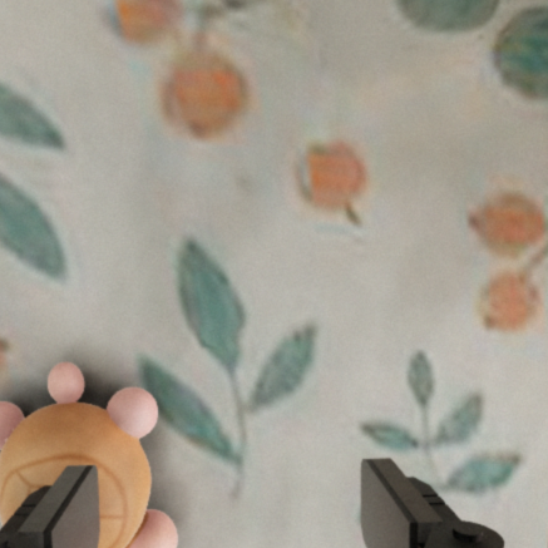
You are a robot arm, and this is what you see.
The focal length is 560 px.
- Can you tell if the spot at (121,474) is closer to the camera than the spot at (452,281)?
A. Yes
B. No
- A
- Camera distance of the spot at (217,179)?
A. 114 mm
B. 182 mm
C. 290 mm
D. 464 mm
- B
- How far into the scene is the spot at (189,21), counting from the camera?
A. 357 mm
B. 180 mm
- B
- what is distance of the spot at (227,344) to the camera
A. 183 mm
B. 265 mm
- A
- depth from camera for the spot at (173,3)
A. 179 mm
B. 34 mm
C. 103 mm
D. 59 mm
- A
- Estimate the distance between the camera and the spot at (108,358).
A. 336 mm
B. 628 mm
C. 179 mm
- C
